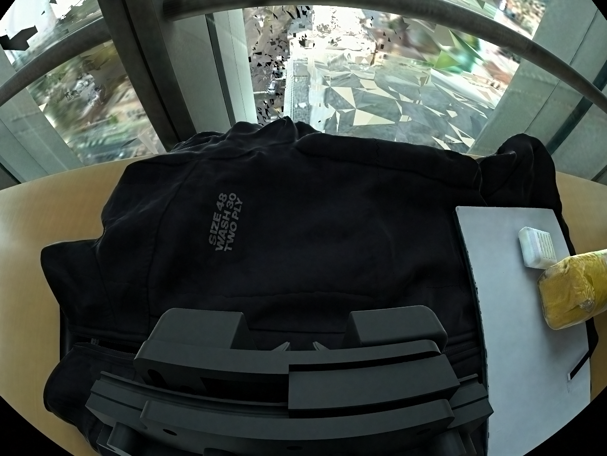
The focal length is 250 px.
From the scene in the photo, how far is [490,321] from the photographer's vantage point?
0.17m

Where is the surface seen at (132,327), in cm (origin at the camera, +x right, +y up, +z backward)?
(-14.1, -8.3, -16.5)

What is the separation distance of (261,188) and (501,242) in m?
0.25

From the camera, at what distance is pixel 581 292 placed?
121mm

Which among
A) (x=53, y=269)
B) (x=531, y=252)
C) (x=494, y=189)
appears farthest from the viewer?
(x=494, y=189)

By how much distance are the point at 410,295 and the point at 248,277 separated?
0.13m

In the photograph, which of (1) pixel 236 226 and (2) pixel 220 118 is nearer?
(1) pixel 236 226

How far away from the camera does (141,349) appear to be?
0.125 ft

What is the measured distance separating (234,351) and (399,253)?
7.24 inches

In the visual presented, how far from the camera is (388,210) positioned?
0.22m

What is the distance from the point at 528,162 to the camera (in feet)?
0.71

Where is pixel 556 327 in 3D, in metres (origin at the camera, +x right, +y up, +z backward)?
(0.248, -0.097, -0.146)

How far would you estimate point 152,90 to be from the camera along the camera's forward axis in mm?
245

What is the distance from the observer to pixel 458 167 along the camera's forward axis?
0.711ft

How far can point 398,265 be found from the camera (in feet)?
0.63

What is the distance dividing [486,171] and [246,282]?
283 millimetres

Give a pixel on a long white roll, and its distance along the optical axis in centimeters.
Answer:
(568,293), 13.5 centimeters

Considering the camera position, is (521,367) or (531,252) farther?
(531,252)
